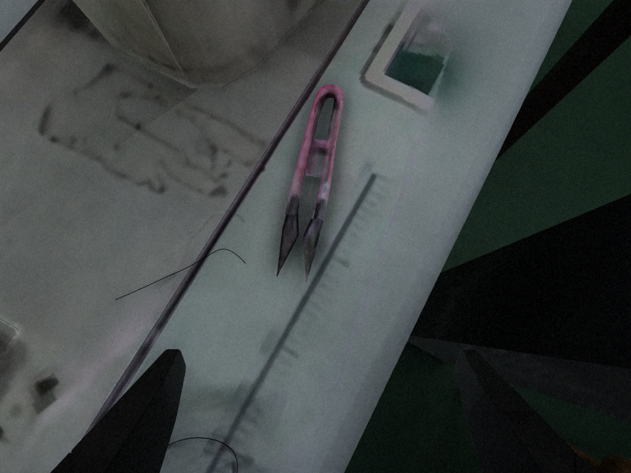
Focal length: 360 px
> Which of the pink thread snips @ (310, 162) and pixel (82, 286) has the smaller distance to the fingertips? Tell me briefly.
Go with the pink thread snips @ (310, 162).
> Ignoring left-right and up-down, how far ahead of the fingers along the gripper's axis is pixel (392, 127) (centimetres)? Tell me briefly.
12.9 cm from the fingertips.
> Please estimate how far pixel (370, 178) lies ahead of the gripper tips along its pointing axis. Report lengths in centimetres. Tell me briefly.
Approximately 10.6 cm.
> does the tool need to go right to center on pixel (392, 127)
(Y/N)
Y
